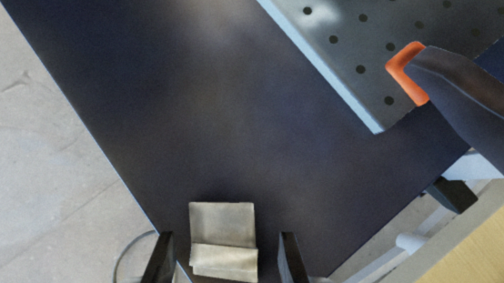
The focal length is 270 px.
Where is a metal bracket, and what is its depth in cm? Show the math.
Location: (229, 253)
Edges: (223, 202), (223, 278)
Size in pixels = 278 - 202 = 76 px
Real size ≈ 4.2 cm
Depth = focal length · real size / size in pixels = 270 · 4.2 / 76 = 14.9 cm
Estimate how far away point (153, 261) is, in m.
0.118
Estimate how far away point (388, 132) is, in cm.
17.2
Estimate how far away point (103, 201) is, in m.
0.929
